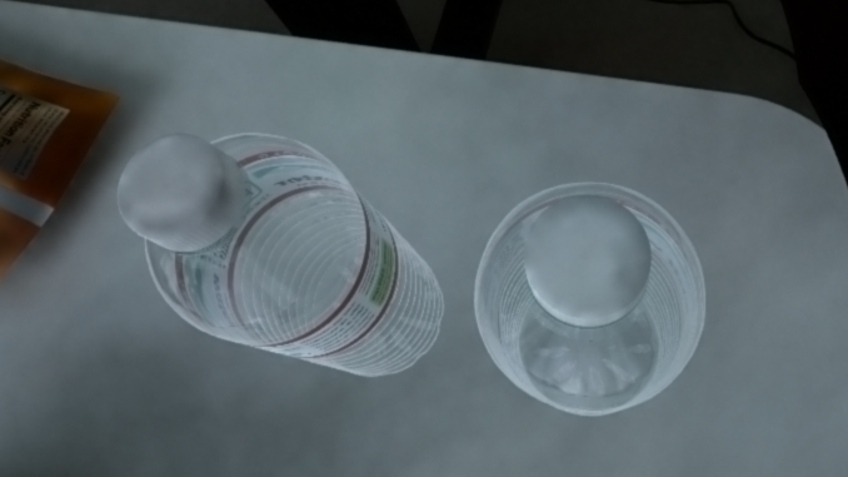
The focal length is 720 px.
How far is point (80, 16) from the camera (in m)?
0.436
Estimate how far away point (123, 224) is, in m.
0.388
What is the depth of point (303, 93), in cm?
39.9
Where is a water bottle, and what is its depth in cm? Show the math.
Pixel: (307, 234)
Edges: (251, 346), (357, 190)
Size in the image = √((357 - 251)² + (346 - 190)²) = 189 px
Actual size ≈ 5.5 cm
Distance = focal length × actual size / size in the image = 720 × 5.5 / 189 = 21.0 cm
